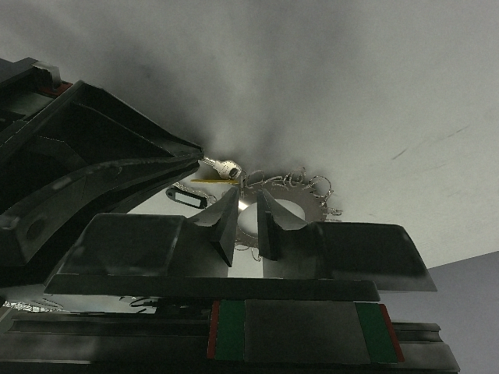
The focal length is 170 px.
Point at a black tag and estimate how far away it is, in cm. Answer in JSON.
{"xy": [199, 201], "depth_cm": 19.6}
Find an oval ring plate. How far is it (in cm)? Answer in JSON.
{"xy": [311, 209], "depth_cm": 20.1}
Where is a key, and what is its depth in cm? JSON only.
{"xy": [223, 168], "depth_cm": 16.1}
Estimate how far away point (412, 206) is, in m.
0.205
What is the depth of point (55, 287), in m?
0.028
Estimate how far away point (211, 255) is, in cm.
6.7
